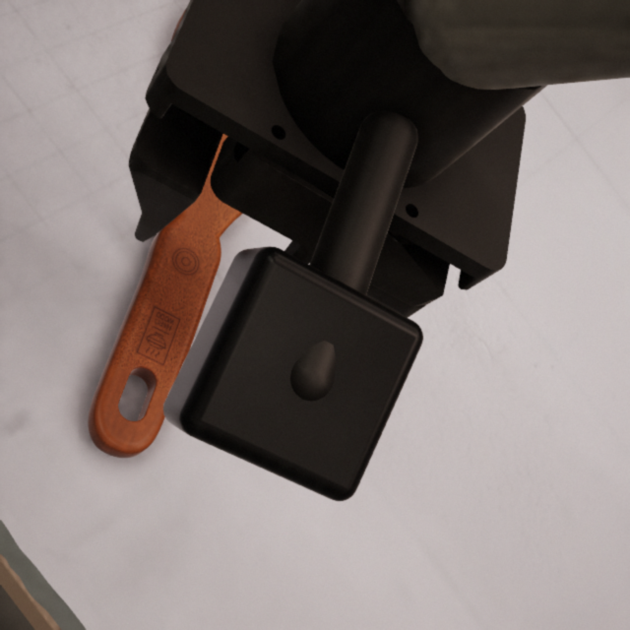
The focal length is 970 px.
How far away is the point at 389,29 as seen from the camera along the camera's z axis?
20.7 centimetres

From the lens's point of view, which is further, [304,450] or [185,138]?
[185,138]

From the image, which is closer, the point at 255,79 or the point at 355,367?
the point at 355,367

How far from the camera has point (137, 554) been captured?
318 millimetres

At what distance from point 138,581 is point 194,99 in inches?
6.54

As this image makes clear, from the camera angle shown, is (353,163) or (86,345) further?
(86,345)

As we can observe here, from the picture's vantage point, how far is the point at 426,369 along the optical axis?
413 millimetres

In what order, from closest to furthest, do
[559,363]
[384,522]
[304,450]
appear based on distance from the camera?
1. [304,450]
2. [384,522]
3. [559,363]

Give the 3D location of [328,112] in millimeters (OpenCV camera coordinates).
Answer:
(3, -48, 229)

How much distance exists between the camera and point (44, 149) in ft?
1.18

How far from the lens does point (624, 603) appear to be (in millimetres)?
421

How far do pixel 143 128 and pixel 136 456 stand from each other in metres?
0.13

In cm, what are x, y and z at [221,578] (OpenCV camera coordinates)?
(-3.2, 9.0, 33.0)

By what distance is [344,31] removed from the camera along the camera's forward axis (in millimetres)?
217

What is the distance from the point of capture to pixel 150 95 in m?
0.23

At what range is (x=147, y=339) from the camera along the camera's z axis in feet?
1.11

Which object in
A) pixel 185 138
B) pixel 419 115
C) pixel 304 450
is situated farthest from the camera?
pixel 185 138

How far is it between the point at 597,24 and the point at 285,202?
95 millimetres

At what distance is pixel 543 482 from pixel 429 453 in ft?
0.20

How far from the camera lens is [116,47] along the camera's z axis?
15.58 inches

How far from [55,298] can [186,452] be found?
2.78 inches

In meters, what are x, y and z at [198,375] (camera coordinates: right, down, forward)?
(-0.023, 0.012, 0.193)

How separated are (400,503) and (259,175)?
18.3 centimetres
